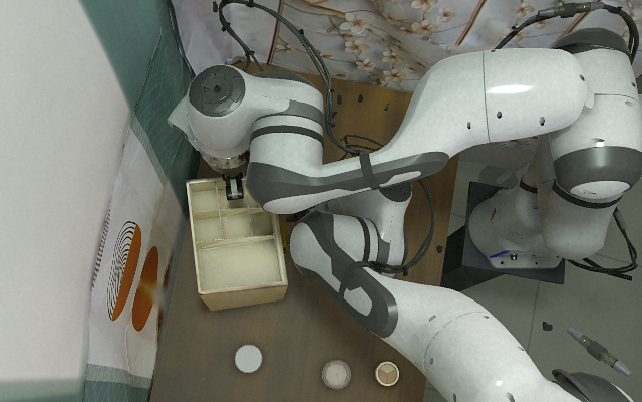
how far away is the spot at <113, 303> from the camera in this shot ~0.923 m
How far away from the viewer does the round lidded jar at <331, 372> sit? ~1.286 m
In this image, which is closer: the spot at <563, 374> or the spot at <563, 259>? the spot at <563, 374>
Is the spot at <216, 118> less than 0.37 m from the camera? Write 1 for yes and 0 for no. 0
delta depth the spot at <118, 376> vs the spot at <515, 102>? ~0.220 m
